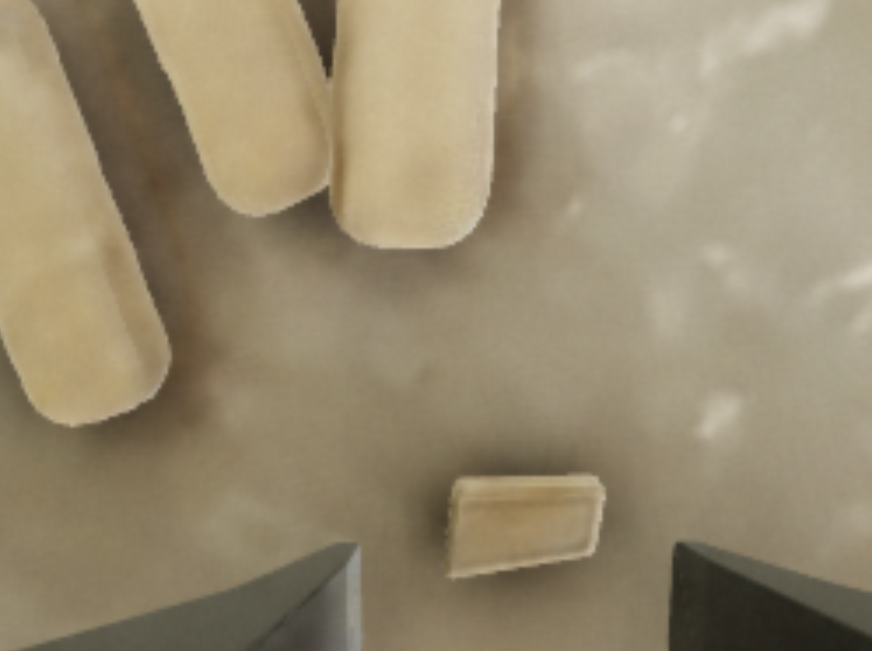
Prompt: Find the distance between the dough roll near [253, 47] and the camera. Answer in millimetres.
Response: 141

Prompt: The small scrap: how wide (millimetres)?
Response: 11

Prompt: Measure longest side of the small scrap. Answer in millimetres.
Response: 19

